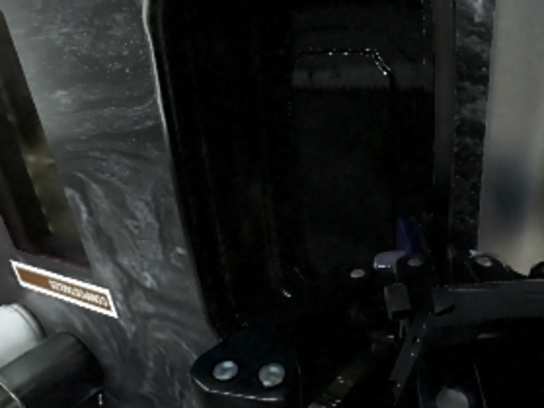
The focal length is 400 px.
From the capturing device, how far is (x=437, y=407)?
6.4 centimetres

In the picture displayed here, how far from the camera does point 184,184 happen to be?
234mm

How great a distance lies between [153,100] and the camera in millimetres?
296

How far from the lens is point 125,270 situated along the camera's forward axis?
1.317 ft

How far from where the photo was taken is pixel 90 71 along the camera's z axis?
324 mm

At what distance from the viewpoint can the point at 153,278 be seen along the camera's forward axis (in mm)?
379

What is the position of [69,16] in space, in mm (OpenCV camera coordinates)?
(-130, -129, 316)

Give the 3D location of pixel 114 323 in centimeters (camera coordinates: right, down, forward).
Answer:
(-15.0, 12.4, 45.6)

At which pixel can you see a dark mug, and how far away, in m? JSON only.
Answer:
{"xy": [34, 395], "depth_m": 0.468}

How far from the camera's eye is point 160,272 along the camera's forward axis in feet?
1.21

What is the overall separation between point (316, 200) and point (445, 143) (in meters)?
0.12

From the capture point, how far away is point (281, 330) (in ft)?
0.31
